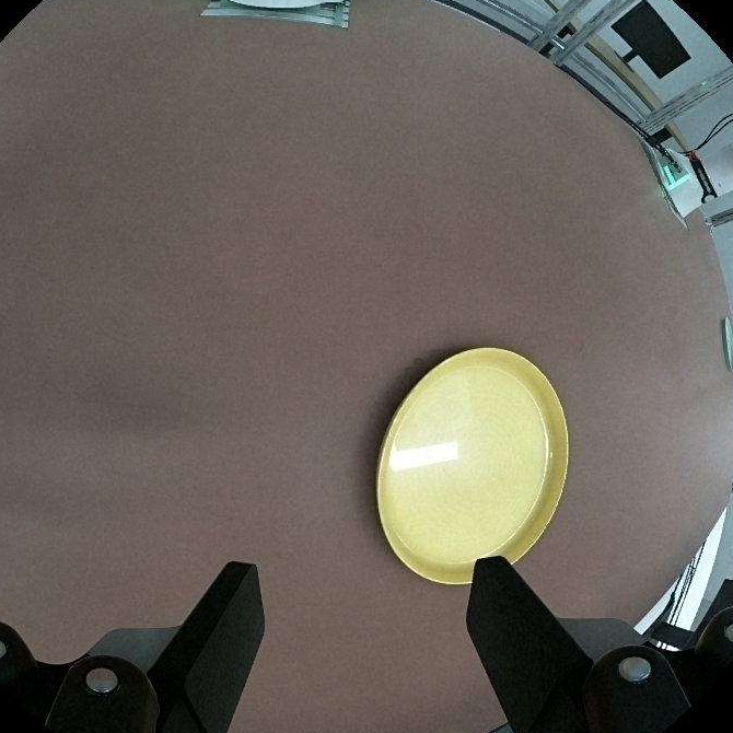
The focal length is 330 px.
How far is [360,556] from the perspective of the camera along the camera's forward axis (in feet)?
0.678

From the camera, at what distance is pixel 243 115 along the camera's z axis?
20.8cm

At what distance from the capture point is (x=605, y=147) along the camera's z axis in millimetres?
420

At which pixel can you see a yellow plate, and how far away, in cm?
[485, 500], 23.8 cm

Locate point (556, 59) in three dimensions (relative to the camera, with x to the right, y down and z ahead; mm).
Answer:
(716, -1128, 695)

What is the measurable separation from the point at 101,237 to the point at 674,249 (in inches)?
37.45

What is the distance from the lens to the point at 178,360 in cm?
18.3

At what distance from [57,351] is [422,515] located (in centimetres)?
28.3

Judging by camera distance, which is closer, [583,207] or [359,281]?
[359,281]

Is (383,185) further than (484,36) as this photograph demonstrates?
No

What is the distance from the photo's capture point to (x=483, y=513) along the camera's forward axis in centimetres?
23.7

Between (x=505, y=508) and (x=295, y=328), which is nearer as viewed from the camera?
(x=295, y=328)

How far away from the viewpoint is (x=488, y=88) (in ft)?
1.038

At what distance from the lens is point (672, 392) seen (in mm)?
391

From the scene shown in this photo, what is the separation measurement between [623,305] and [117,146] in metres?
0.582

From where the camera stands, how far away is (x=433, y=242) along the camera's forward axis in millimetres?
250

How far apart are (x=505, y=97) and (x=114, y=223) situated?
19.32 inches

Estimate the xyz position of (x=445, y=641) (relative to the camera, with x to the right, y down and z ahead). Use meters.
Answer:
(0.074, 0.249, 0.221)
